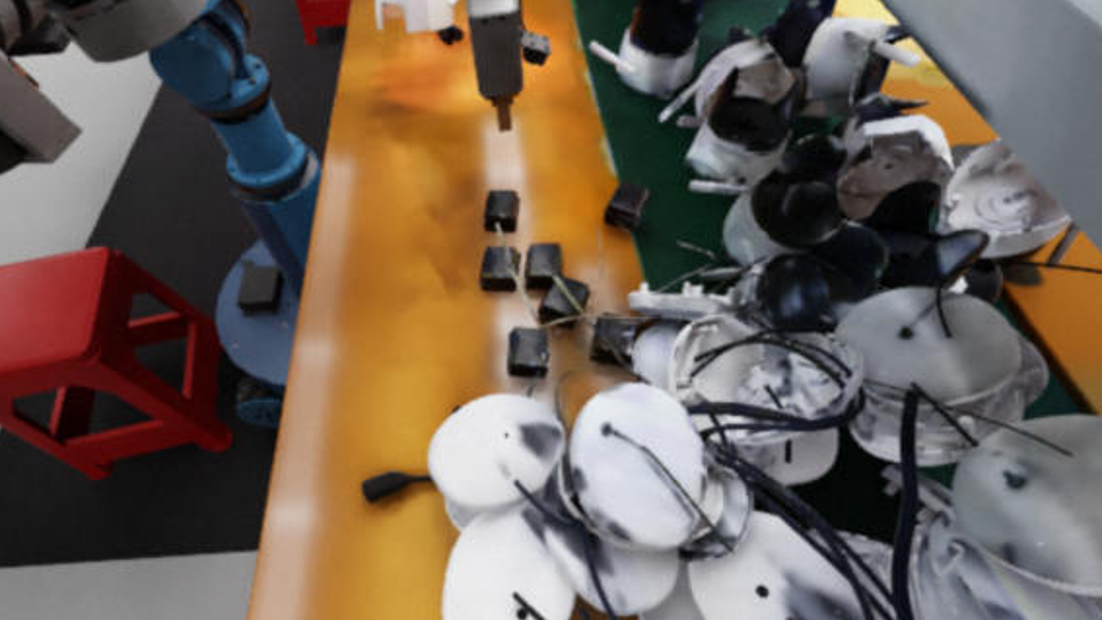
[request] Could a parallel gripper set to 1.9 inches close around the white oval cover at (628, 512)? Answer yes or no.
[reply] no
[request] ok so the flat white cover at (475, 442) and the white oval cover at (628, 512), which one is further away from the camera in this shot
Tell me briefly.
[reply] The flat white cover, by depth.
